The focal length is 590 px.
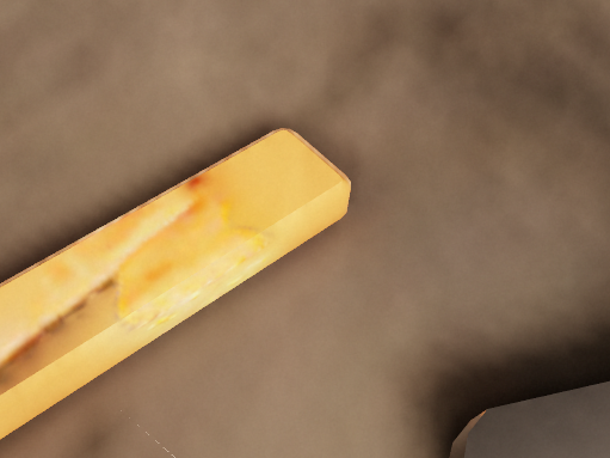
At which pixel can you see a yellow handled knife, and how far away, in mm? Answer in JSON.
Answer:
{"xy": [28, 319], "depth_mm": 104}

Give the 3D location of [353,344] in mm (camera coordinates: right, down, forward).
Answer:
(9, 22, 117)

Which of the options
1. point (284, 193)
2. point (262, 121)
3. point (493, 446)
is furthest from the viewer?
point (262, 121)

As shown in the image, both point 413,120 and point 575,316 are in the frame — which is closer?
point 575,316

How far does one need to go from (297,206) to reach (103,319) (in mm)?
41

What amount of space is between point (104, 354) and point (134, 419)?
13 millimetres

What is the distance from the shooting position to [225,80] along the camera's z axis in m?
0.15

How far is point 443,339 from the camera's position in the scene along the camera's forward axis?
0.386 ft

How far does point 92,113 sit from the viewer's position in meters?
0.14

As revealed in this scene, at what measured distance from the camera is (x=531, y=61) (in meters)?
0.15

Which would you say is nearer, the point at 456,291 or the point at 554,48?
the point at 456,291

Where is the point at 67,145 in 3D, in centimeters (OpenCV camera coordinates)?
(-5.6, -2.0, 13.6)

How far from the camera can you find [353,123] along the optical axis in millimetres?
141

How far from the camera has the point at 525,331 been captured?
119mm

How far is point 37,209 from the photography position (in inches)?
5.04

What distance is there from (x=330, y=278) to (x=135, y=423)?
0.151ft

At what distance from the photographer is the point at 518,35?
0.508ft

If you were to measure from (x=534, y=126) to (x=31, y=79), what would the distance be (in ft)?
0.41
